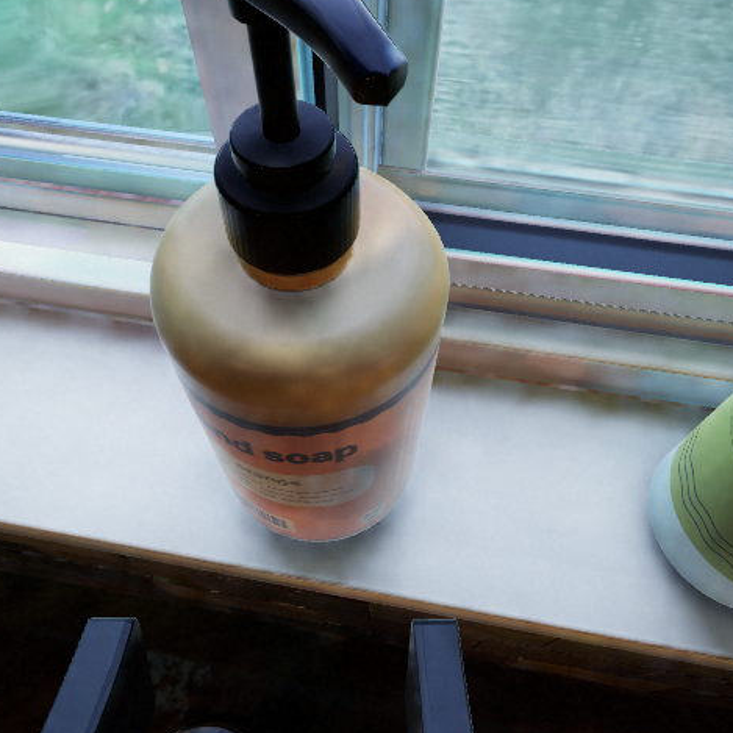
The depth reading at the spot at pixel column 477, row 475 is 0.242m.
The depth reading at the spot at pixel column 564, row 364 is 0.248m.
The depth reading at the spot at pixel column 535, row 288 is 0.244m.
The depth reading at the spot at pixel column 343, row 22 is 0.073m.
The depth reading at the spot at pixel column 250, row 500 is 0.197m.
